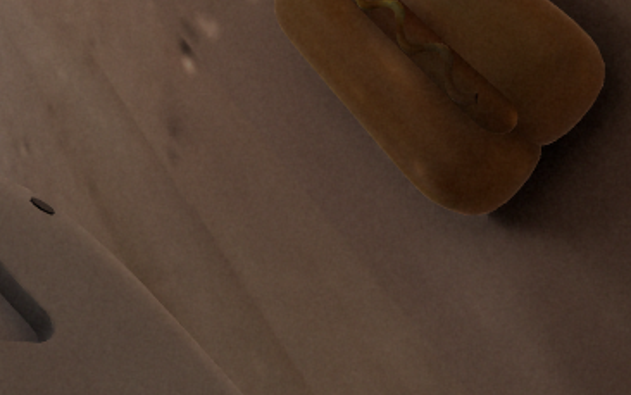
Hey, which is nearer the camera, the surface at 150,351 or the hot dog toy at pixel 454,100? surface at 150,351
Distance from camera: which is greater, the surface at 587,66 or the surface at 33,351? surface at 587,66
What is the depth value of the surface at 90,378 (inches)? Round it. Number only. 3
